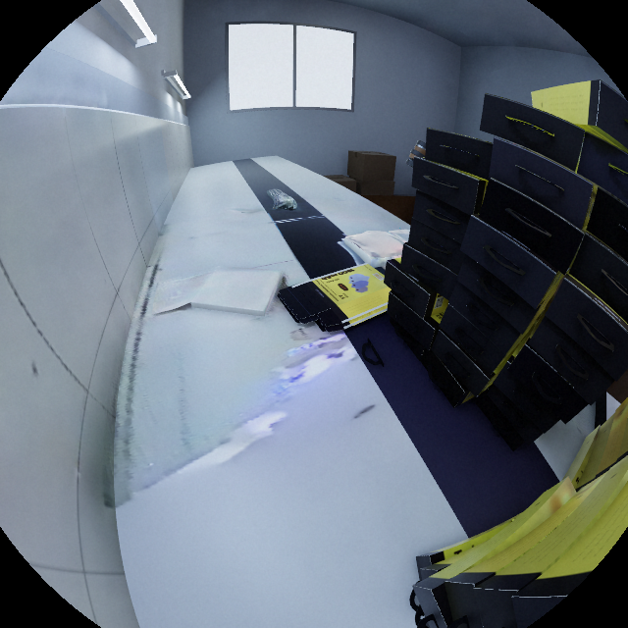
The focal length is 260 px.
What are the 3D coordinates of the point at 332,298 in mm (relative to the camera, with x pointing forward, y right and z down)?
(533, 37, -31)

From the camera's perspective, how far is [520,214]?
0.178 m

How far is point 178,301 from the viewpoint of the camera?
53.3 cm

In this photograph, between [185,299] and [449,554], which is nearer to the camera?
[449,554]

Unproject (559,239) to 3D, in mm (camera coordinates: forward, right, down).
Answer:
(151, 216, -65)

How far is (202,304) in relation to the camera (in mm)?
519

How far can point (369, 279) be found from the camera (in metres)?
0.592

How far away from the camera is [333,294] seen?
543 millimetres

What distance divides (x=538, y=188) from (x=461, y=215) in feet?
0.393

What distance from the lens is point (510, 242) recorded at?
19.7 centimetres

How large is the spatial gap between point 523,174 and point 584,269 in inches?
4.17

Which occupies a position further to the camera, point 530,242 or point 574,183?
point 530,242

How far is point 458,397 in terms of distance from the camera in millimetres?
340

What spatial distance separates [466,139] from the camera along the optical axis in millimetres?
215

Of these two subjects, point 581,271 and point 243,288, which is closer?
point 581,271

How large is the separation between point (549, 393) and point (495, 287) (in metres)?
0.141

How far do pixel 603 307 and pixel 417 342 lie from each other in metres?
0.313
